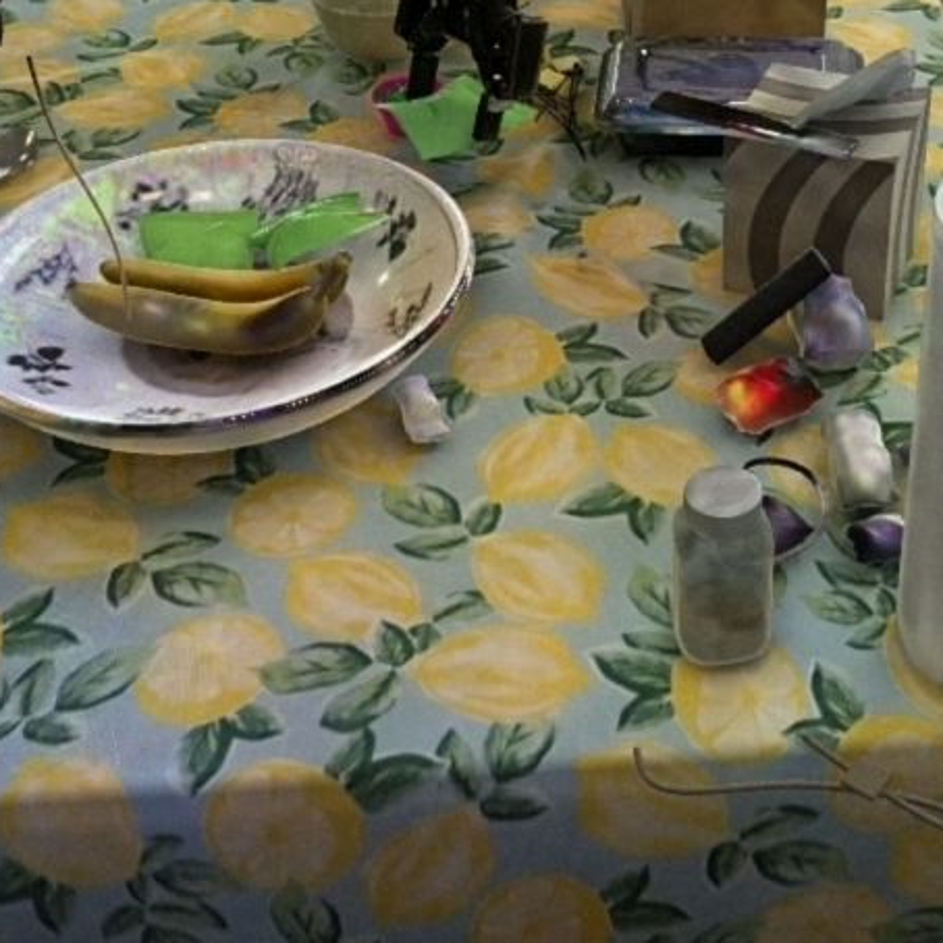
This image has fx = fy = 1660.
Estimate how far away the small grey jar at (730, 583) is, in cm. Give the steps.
Physical size ≈ 5.2 cm
Edges: (673, 583), (772, 583)
Size in pixels = 772 - 673 = 99 px
Distance = focal length · physical size / size in pixels = 1660 · 5.2 / 99 = 87.2 cm
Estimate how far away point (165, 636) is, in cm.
90.8
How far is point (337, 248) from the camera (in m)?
1.193
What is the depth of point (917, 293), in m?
1.190
